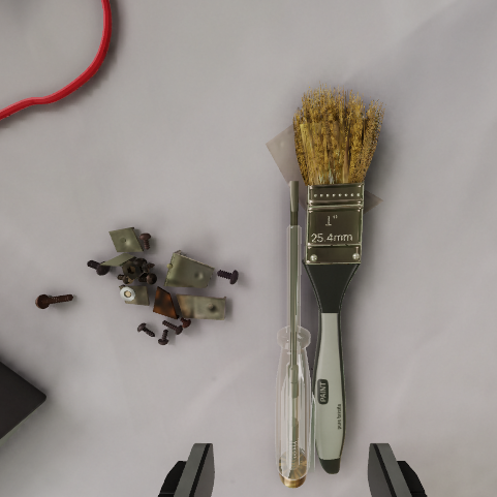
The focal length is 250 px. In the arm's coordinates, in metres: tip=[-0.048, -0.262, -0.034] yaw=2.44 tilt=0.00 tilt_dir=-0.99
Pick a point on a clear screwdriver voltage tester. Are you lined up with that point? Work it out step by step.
Clear screwdriver voltage tester: at (298, 443)
Where the gripper would land: (290, 414)
Gap right in the image ≈ 0.004 m
Gap up in the image ≈ -0.017 m
Image right, in the arm's axes = (cos(yaw), sin(yaw)) = (cos(2.44), sin(2.44)) = (-0.764, 0.645)
Image up, in the arm's axes = (-sin(yaw), cos(yaw)) = (-0.645, -0.764)
Move = gap right * image right + gap up * image up = 0.004 * (-0.764, 0.645) + (-0.017) * (-0.645, -0.764) = (0.008, 0.016) m
New position = tip + move = (-0.048, -0.262) + (0.008, 0.016) = (-0.040, -0.246) m
Length of the move = sqrt(0.008^2 + 0.016^2) = 0.018 m
Lined up (within 0.02 m)? 0.018 < 0.02, so yes
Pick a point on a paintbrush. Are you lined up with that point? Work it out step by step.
Paintbrush: at (334, 203)
Where the gripper would land: (290, 414)
Gap right in the image ≈ 0.018 m
Gap up in the image ≈ 0.104 m
Image right, in the arm's axes = (cos(yaw), sin(yaw)) = (cos(2.44), sin(2.44)) = (-0.764, 0.645)
Image up, in the arm's axes = (-sin(yaw), cos(yaw)) = (-0.645, -0.764)
Move = gap right * image right + gap up * image up = 0.018 * (-0.764, 0.645) + 0.104 * (-0.645, -0.764) = (-0.081, -0.068) m
New position = tip + move = (-0.048, -0.262) + (-0.081, -0.068) = (-0.129, -0.330) m
Length of the move = sqrt((-0.081)^2 + (-0.068)^2) = 0.106 m
Lined up (within 0.02 m)? 0.106 >= 0.02, so no
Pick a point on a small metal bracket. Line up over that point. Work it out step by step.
Small metal bracket: at (186, 277)
Where the gripper would land: (290, 414)
Gap right in the image ≈ -0.052 m
Gap up in the image ≈ 0.068 m
Image right, in the arm's axes = (cos(yaw), sin(yaw)) = (cos(2.44), sin(2.44)) = (-0.764, 0.645)
Image up, in the arm's axes = (-sin(yaw), cos(yaw)) = (-0.645, -0.764)
Move = gap right * image right + gap up * image up = -0.052 * (-0.764, 0.645) + 0.068 * (-0.645, -0.764) = (-0.004, -0.085) m
New position = tip + move = (-0.048, -0.262) + (-0.004, -0.085) = (-0.052, -0.347) m
Length of the move = sqrt((-0.004)^2 + (-0.085)^2) = 0.085 m
Lined up before the move (within 0.02 m)? 0.085 >= 0.02, so no
